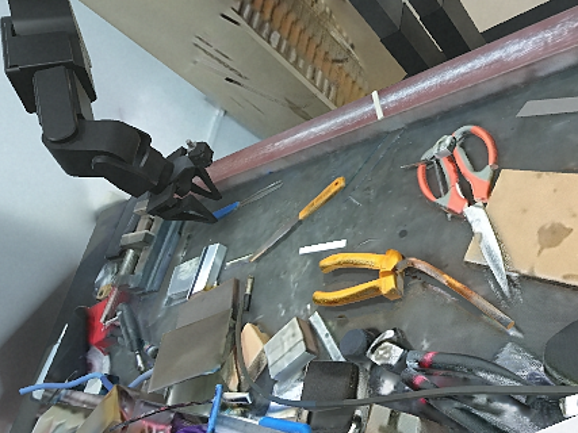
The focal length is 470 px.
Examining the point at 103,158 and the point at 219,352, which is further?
the point at 103,158

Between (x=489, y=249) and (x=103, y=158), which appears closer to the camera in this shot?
(x=489, y=249)

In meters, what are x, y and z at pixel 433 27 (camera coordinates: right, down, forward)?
(0.283, -0.362, 0.924)

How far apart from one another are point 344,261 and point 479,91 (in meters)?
0.240

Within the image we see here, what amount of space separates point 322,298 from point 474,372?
20.8cm

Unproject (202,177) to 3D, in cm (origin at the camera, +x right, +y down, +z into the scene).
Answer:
(-13.4, -5.8, 78.4)

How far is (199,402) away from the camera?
1.815 ft

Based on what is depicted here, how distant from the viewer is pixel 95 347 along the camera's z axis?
91.4 centimetres

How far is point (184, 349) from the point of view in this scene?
0.636 m

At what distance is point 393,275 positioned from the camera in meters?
0.476

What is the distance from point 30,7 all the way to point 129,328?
0.527 meters

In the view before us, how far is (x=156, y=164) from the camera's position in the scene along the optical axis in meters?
0.712

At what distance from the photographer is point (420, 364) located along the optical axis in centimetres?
39.6

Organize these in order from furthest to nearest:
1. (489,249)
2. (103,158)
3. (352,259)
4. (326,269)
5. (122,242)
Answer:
1. (122,242)
2. (103,158)
3. (326,269)
4. (352,259)
5. (489,249)

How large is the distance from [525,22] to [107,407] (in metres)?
1.261

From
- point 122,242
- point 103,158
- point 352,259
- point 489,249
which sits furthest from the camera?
point 122,242

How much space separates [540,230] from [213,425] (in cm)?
40.0

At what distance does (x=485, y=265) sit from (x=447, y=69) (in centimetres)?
24.9

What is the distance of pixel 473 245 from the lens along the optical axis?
439 millimetres

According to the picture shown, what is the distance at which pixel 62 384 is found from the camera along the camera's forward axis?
83.9cm

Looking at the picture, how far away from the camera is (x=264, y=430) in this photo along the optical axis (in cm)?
47.4

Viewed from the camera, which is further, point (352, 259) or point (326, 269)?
point (326, 269)

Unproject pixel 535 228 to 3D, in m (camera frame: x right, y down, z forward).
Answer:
(0.220, 0.010, 0.400)
